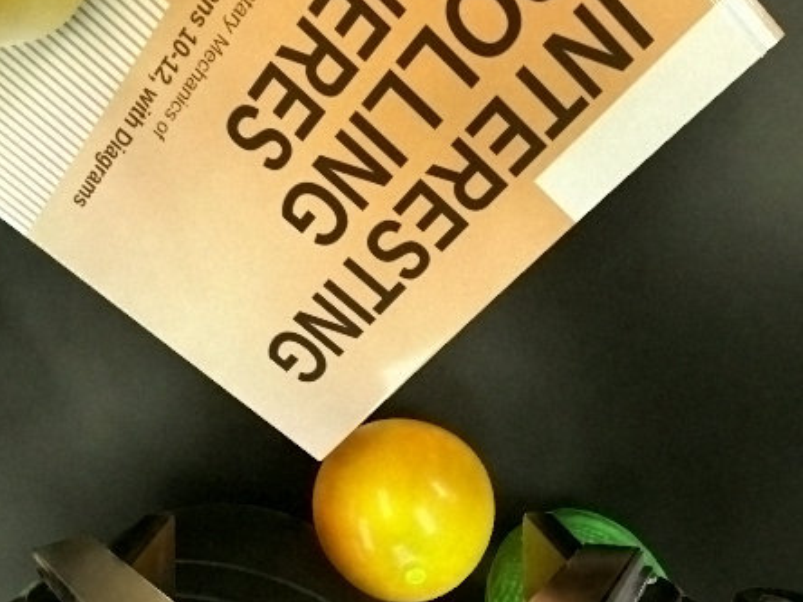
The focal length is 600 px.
Q: The black bowl located at (293, 541): still ahead of the fingertips after they advance 5 cm in the direction they face? Write 1 for yes and 0 for no.
A: 1
Q: Camera-to-yellow ball located at (406, 510) range (cm)?
A: 21.1
Q: Need the left-right offset of the yellow ball located at (406, 510) wrt the fingertips. Measure in cm.
A: 2.1 right
Q: I want to point straight at the black bowl located at (293, 541). In my camera view, up or down?
A: down
